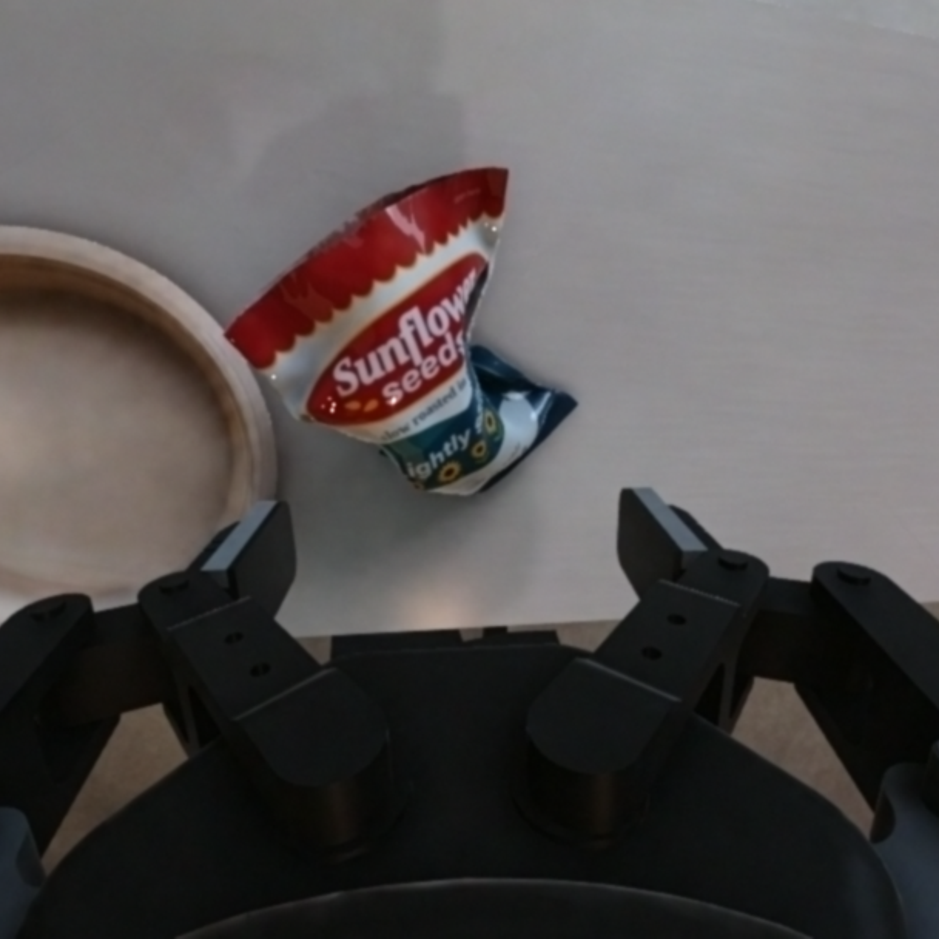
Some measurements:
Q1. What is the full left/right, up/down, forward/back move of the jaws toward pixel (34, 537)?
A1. 22.7 centimetres left, 7.4 centimetres down and 14.3 centimetres forward.

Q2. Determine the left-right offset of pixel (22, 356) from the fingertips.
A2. 21.8 centimetres left to line up with pixel (22, 356).

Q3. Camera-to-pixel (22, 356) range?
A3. That's 28.5 centimetres.

